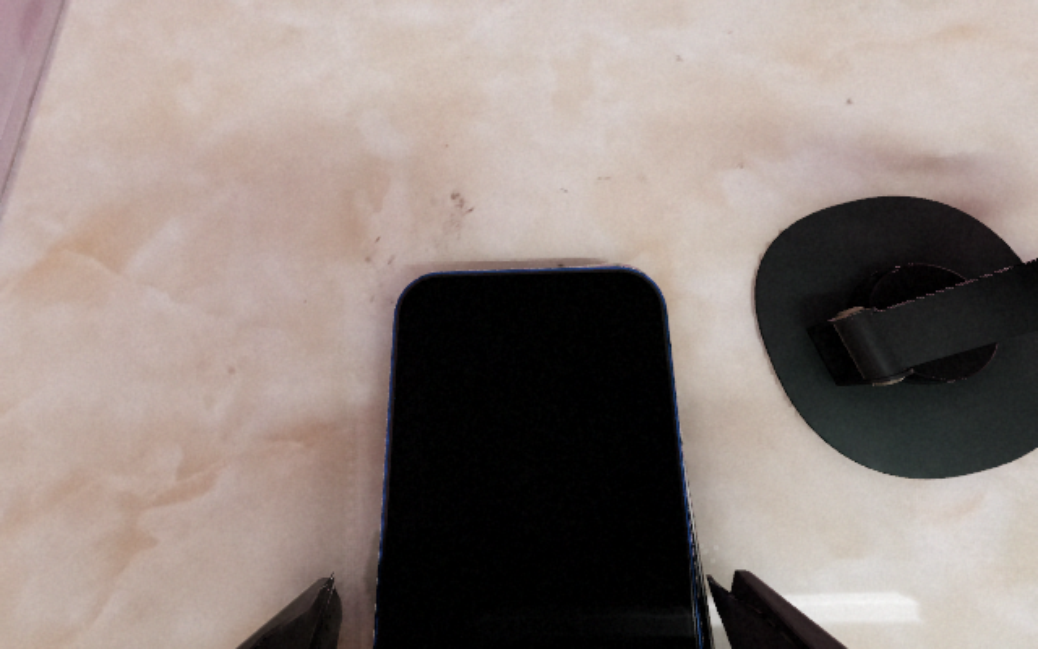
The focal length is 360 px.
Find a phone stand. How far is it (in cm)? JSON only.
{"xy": [881, 359], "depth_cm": 9.1}
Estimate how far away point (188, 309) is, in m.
0.120
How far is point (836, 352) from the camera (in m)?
0.104
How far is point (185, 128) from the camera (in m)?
0.136
